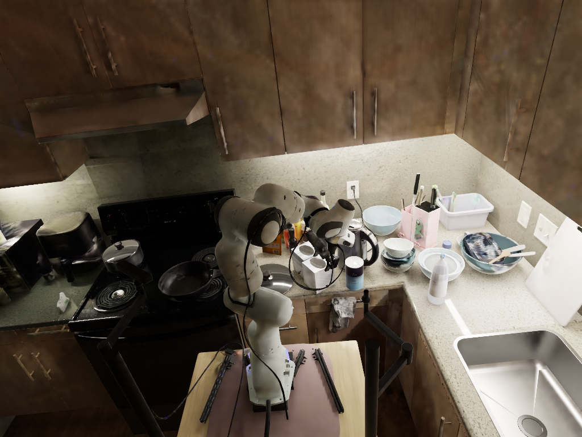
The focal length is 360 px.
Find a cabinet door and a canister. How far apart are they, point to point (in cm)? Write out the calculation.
Cabinet door: at (391, 74), depth ≈ 150.4 cm
Canister: at (353, 271), depth ≈ 162.3 cm
Difference in the image plane ≈ 85.3 cm
Depth difference = 162.3 - 150.4 = 11.9 cm
Total distance = √(difference in the image plane² + depth difference²) = √(85.3² + 11.9²) = 86.1 cm
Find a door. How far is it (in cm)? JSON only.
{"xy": [501, 93], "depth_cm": 126.0}
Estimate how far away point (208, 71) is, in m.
1.466
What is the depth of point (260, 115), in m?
1.567
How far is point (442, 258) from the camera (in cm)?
145.1
